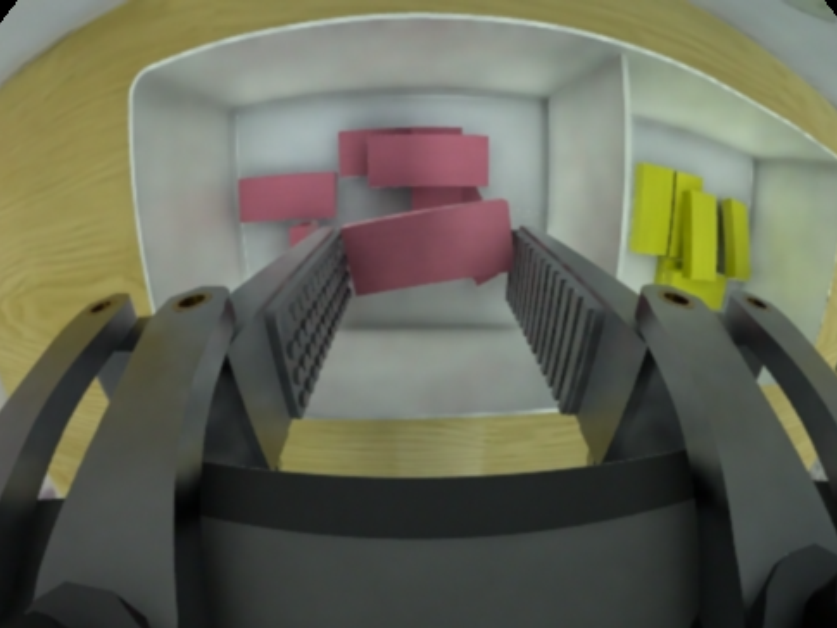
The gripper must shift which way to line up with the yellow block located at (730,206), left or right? Easy: right.
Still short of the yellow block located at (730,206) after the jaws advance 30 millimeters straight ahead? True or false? true
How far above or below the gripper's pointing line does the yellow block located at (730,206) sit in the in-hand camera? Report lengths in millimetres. Moving 26 millimeters up aligns it.
